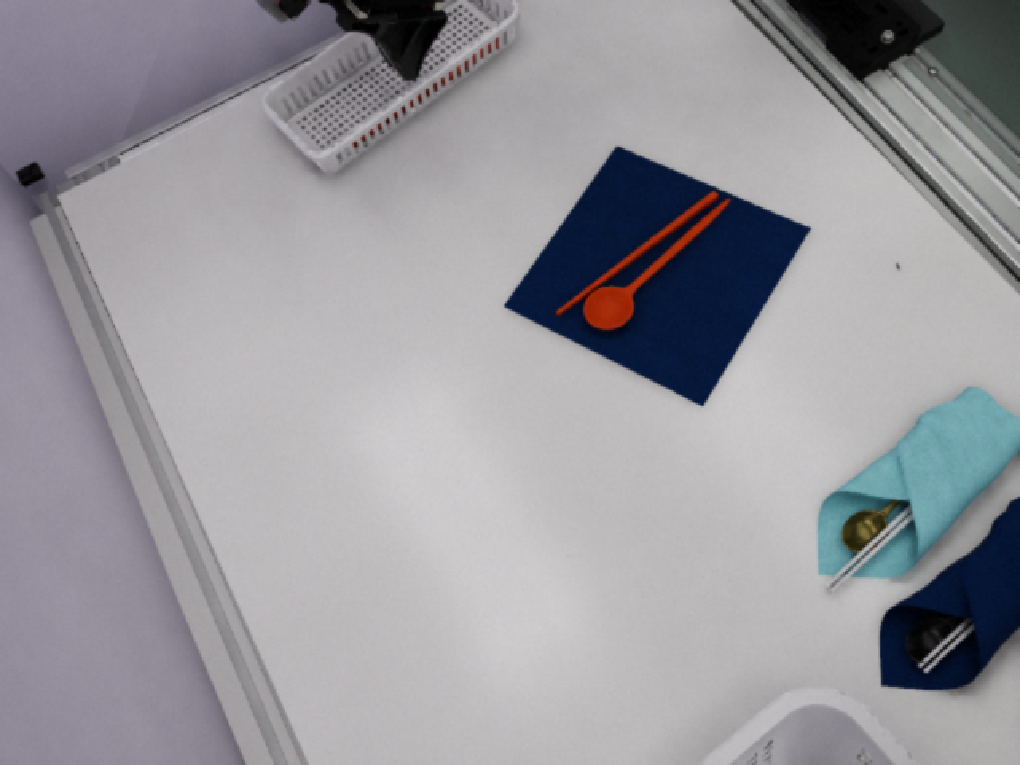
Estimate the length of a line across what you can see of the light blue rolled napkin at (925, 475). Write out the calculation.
Actual size: about 19.2 cm
Endpoints: (826, 575), (998, 403)
Size in the image = sqrt((998 - 826)^2 + (575 - 403)^2) = 243 px
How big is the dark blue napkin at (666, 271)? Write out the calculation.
Actual size: about 19.8 cm
Endpoints: (564, 220), (756, 317)
Size in the image = sqrt((756 - 564)^2 + (317 - 220)^2) = 215 px
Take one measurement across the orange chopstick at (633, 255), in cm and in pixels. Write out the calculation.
Actual size: about 18.7 cm
Endpoints: (556, 313), (716, 193)
Size in the image = sqrt((716 - 556)^2 + (313 - 193)^2) = 200 px
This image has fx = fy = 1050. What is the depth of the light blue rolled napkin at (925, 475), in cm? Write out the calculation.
Depth = focal length * actual size / size in the image = 1050 * 19.2 / 243 = 83.0 cm
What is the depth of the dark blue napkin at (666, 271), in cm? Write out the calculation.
Depth = focal length * actual size / size in the image = 1050 * 19.8 / 215 = 96.7 cm
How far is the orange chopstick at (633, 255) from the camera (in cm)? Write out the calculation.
Depth = focal length * actual size / size in the image = 1050 * 18.7 / 200 = 98.2 cm
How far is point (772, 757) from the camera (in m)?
0.708
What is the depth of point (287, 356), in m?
0.951
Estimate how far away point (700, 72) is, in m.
1.030
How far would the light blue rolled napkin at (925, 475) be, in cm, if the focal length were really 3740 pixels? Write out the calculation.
Depth = focal length * actual size / size in the image = 3740 * 19.2 / 243 = 295.5 cm
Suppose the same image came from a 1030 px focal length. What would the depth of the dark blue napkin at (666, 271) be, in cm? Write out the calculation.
Depth = focal length * actual size / size in the image = 1030 * 19.8 / 215 = 94.9 cm
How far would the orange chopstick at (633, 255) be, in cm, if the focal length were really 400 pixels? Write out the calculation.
Depth = focal length * actual size / size in the image = 400 * 18.7 / 200 = 37.4 cm
